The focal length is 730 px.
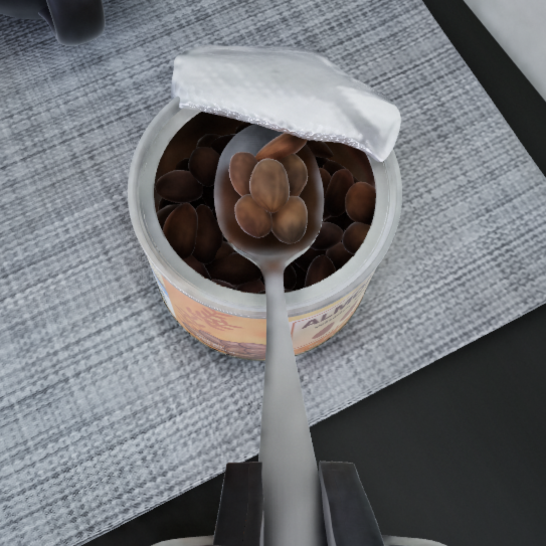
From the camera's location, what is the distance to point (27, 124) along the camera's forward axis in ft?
0.99

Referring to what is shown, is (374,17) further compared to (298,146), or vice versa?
(374,17)

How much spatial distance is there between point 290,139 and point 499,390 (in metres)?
0.12

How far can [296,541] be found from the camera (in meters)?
0.13

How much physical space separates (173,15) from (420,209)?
0.14 metres

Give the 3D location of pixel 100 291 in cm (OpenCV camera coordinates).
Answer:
(-6.6, 0.7, 27.9)

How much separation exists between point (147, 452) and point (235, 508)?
144 millimetres

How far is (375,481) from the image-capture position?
260 mm

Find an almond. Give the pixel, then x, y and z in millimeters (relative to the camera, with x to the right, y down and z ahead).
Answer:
[294, 211], at (6, -19, 221)

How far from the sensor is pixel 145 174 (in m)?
0.23

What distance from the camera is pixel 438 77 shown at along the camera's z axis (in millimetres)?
316

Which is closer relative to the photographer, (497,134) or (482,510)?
(482,510)

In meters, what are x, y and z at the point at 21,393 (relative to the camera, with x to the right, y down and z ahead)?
(-0.092, 0.044, 0.265)

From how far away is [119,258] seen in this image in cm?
28.4

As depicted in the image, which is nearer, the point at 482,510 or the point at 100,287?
the point at 482,510

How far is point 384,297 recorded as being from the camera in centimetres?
28.1

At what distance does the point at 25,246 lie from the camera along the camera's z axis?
28.4 centimetres

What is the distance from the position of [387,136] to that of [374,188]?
2.9cm
